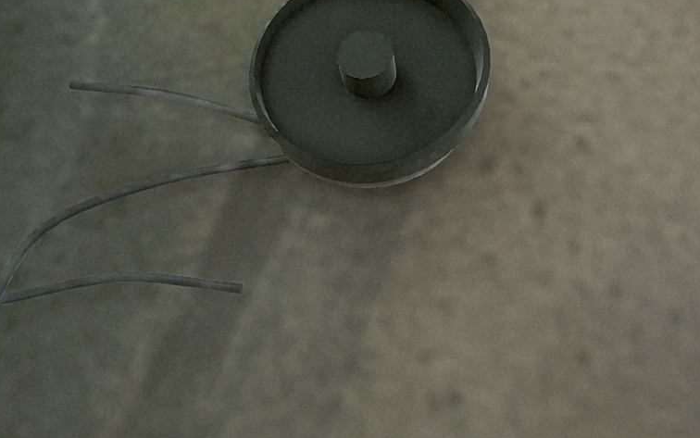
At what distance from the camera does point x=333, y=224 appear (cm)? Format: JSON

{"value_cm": 41.3}

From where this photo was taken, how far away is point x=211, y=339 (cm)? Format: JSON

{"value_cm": 39.1}

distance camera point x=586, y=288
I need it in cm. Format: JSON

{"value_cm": 39.6}

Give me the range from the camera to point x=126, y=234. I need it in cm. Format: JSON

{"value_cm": 41.3}

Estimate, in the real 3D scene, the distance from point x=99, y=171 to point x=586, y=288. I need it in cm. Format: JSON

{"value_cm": 34.8}

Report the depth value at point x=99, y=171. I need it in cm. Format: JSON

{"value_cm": 42.8}

